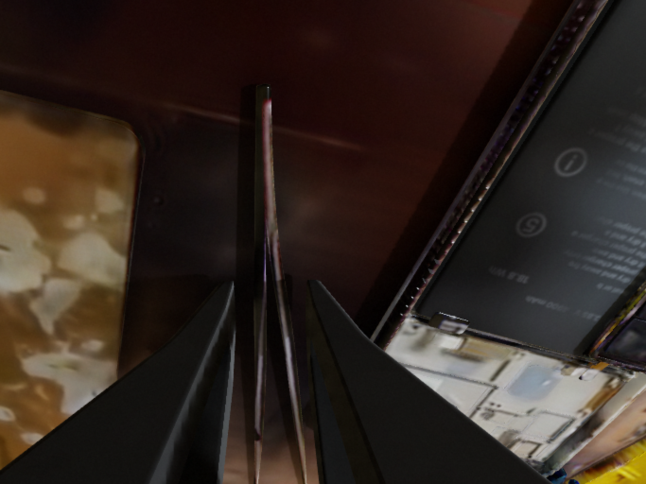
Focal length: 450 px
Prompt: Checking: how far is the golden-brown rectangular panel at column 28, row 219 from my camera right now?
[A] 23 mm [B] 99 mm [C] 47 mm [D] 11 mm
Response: B

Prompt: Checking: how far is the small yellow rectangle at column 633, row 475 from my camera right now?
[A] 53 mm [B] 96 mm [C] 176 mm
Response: C

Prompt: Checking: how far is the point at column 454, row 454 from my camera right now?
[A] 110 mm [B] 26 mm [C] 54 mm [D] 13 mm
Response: C

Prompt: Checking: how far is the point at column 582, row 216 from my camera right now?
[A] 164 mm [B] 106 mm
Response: B

